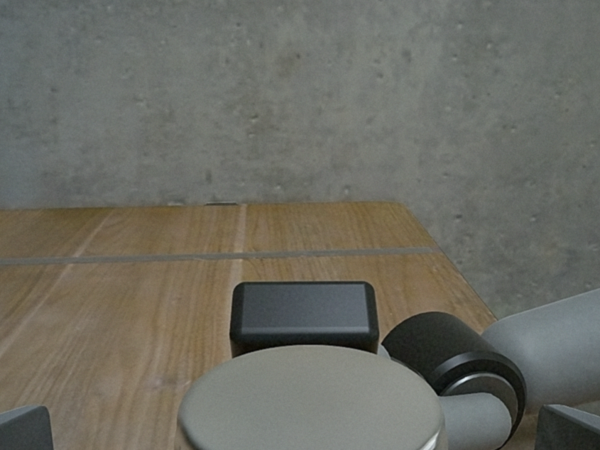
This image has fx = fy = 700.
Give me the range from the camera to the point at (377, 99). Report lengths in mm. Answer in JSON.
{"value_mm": 932}
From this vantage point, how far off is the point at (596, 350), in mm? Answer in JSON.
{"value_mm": 354}
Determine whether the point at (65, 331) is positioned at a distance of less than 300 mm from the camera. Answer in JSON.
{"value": false}
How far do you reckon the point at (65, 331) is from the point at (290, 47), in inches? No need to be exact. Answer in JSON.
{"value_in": 20}
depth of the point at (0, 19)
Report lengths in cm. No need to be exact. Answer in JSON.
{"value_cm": 88}
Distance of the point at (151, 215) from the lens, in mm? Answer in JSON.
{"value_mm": 901}
